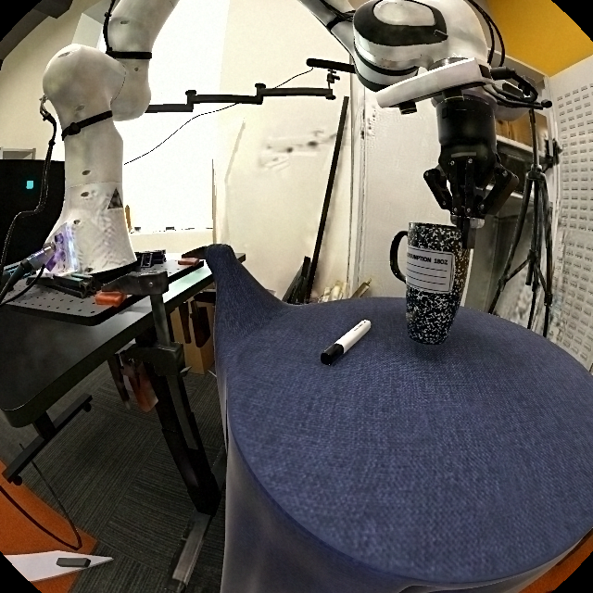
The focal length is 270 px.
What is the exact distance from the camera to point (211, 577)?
45.1 centimetres

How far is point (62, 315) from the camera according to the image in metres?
0.23

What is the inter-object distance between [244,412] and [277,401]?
39mm

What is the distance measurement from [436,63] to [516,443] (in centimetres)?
42.3

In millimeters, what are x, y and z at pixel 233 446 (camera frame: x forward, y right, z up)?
(224, -59, -142)

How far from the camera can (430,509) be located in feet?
0.46

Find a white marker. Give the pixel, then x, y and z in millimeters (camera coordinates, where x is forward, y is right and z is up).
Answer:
(349, 342), at (377, 76, -66)

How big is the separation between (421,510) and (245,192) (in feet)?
5.06

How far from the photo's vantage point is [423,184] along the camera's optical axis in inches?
41.14

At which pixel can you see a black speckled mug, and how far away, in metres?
[434,275], 0.292 metres

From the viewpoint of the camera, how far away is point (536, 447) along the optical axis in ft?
0.54

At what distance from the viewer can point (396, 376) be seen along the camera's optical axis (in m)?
0.32

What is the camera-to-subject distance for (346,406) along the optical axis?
0.27 m

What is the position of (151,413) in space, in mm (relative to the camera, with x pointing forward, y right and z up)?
(1138, -733, -593)

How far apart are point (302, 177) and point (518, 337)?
50.59 inches

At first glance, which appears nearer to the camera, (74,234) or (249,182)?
(74,234)

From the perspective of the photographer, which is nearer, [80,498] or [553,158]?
[80,498]

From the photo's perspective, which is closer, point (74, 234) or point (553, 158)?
point (74, 234)

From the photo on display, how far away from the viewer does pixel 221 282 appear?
42.7 cm
